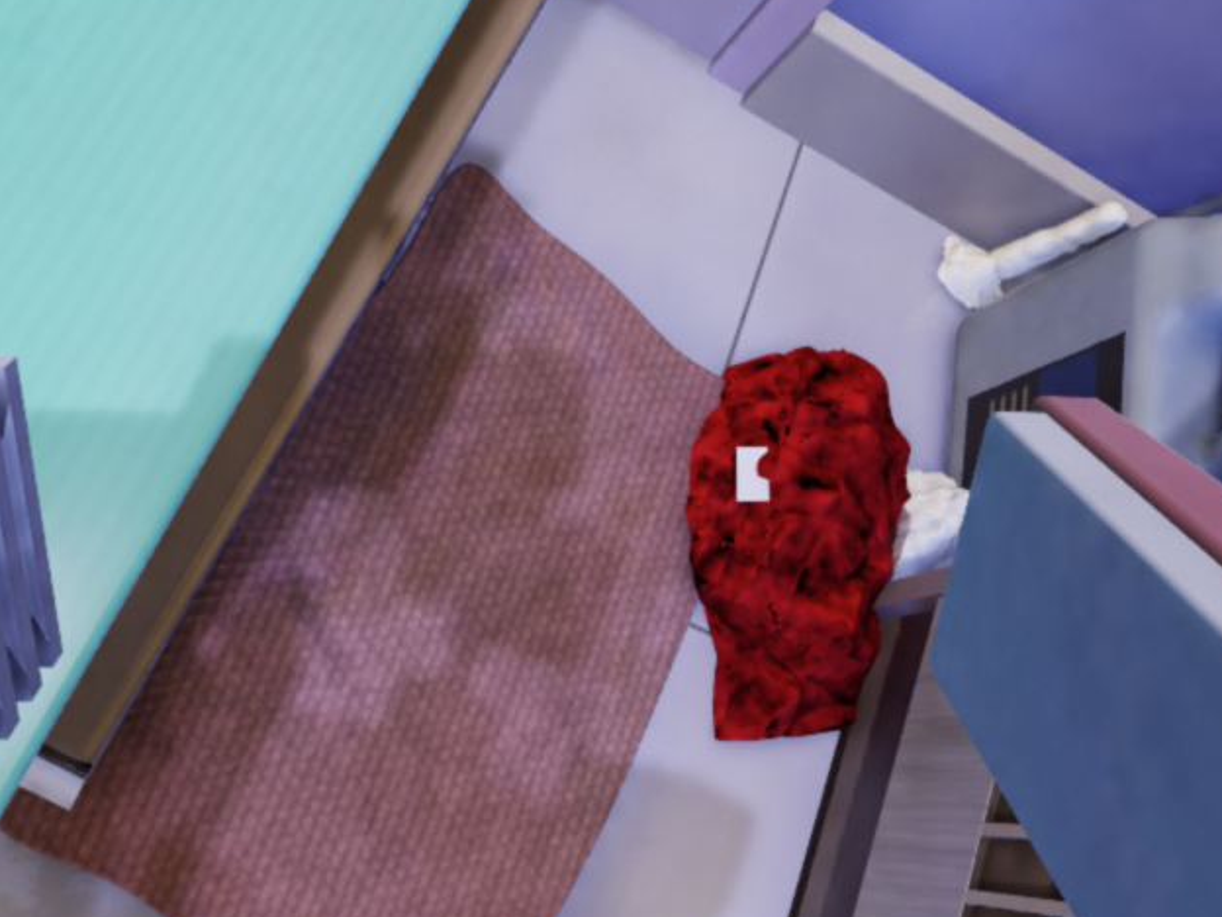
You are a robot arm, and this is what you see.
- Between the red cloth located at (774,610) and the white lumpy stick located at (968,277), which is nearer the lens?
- Pretty sure it's the red cloth.
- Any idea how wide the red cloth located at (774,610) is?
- Around 14.9 centimetres across.
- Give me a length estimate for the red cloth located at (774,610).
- My estimate is 29.8 centimetres.
